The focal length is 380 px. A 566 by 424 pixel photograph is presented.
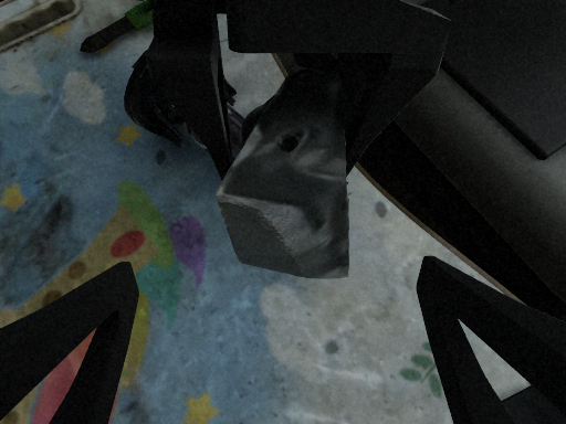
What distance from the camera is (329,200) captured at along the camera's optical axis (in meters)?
0.145

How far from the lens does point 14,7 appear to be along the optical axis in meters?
0.362

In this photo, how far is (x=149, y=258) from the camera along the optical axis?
26.4cm

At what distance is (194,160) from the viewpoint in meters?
0.291

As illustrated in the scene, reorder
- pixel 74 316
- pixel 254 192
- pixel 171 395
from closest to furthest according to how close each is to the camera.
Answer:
1. pixel 74 316
2. pixel 254 192
3. pixel 171 395

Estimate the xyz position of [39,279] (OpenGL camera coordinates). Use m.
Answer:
(-0.169, -0.047, -0.262)

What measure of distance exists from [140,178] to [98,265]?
70 mm

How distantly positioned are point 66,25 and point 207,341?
1.035ft

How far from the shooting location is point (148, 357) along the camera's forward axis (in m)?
0.240

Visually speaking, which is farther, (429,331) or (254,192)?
(254,192)

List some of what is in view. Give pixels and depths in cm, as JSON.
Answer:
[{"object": "grey faceted block", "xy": [284, 163], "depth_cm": 14.5}, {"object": "green utility knife", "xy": [127, 23], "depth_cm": 34.0}]

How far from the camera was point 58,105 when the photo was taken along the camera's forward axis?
1.039ft

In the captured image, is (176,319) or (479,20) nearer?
(176,319)

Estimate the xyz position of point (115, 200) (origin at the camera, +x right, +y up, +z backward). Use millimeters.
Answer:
(-125, 9, -282)

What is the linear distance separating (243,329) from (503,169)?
10.45 inches

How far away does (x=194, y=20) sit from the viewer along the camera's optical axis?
5.08 inches

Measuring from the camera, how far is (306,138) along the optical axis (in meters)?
0.151

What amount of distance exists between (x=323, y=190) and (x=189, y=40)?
0.071 m
